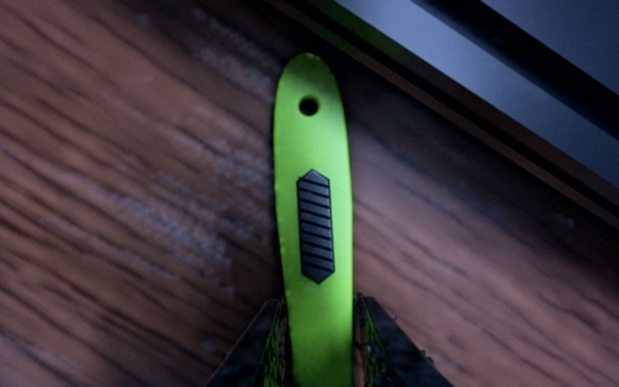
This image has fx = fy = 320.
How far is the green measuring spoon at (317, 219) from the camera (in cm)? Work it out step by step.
Actual span ≈ 1.9 cm
Edges: (277, 221), (351, 219)
Apparent span = √((351 - 277)² + (221 - 219)²) = 74 px
Distance = focal length · actual span / apparent span = 320 · 1.9 / 74 = 8.2 cm
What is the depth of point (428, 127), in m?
0.09
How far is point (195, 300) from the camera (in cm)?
10.1
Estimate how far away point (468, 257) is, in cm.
9.8
